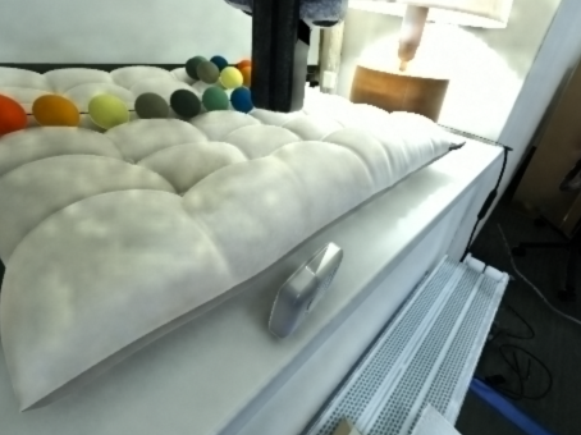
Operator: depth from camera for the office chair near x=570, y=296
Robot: 107.4 cm
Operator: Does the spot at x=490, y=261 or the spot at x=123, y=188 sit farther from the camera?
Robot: the spot at x=490, y=261
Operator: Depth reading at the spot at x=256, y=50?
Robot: 8.5 cm
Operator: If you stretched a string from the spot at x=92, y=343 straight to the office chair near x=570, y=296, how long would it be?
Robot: 165.4 cm
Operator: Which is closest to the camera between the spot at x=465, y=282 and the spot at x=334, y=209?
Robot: the spot at x=334, y=209
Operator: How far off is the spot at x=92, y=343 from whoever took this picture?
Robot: 12.1 cm
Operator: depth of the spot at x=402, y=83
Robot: 39.4 cm
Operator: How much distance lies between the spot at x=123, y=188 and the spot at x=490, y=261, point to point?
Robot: 162.6 cm
